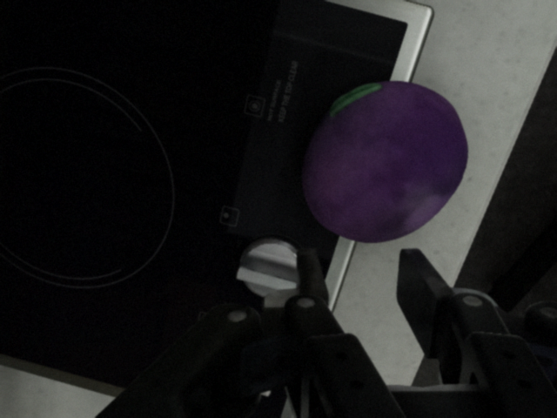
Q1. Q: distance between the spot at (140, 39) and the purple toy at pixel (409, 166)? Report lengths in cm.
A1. 16.3

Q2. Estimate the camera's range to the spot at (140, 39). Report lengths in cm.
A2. 25.9

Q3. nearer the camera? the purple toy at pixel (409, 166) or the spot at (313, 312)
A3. spot at (313, 312)

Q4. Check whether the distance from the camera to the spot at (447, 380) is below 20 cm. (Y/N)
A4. Y

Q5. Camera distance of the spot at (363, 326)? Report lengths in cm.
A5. 30.7

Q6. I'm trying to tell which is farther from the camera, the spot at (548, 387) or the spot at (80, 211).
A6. spot at (80, 211)

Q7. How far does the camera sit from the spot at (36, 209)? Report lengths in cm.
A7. 29.9

